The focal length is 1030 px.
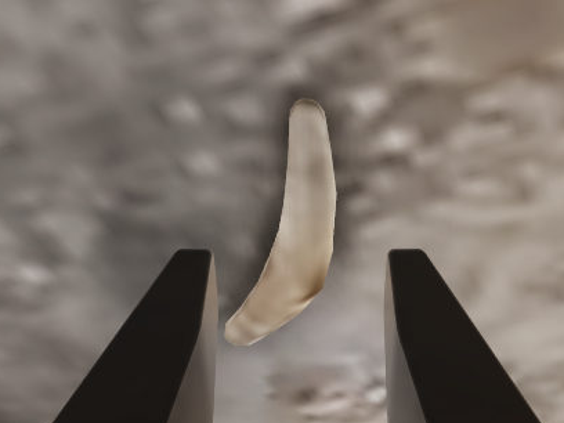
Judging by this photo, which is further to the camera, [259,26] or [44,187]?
[44,187]

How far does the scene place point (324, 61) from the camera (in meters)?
0.117

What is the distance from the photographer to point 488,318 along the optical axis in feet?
0.504

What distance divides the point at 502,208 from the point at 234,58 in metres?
0.042

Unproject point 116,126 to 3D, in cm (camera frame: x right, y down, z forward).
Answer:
(-2.0, -1.0, 12.6)

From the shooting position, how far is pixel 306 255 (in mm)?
133

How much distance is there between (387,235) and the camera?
140 mm

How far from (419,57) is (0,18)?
47 mm

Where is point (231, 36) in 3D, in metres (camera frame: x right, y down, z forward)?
(-0.006, -0.019, 0.115)

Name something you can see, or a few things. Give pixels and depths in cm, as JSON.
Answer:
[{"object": "short cream twig", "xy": [302, 217], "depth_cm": 12.9}]

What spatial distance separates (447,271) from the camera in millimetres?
145

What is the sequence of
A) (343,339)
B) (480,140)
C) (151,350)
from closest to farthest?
1. (151,350)
2. (480,140)
3. (343,339)

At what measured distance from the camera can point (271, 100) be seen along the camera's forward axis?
12.2 centimetres

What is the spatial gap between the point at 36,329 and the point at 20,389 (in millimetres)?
19

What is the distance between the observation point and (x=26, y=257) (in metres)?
0.147

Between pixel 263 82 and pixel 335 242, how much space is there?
3.0 cm

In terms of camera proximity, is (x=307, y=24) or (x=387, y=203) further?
(x=387, y=203)

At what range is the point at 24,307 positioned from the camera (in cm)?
15.6
